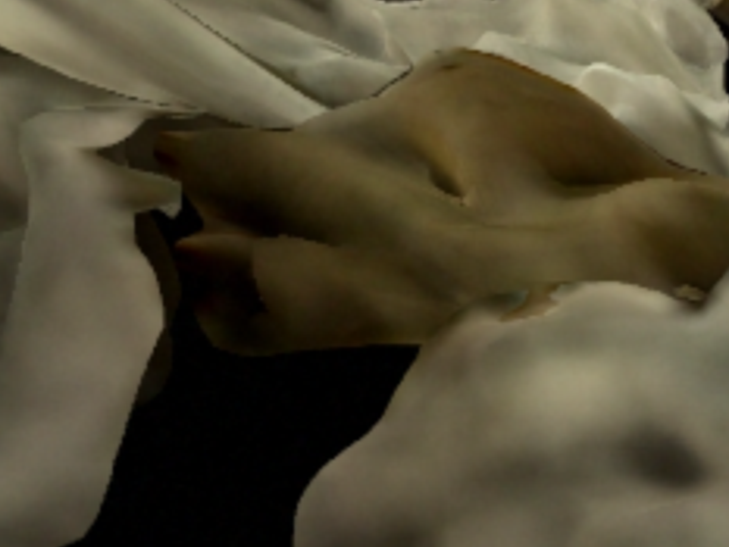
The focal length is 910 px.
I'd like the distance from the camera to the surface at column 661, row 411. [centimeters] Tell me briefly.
6.2 cm, roughly.
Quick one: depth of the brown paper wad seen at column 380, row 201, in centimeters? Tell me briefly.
9.2 cm from the camera.
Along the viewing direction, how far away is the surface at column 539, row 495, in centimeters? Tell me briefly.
Roughly 6.1 cm.
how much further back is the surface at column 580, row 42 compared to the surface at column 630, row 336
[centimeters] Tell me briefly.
7.4 cm more distance.
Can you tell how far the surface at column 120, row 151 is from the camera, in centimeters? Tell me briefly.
Roughly 9.7 cm from the viewpoint.
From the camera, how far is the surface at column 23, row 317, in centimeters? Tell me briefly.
I'd estimate 7.6 cm.
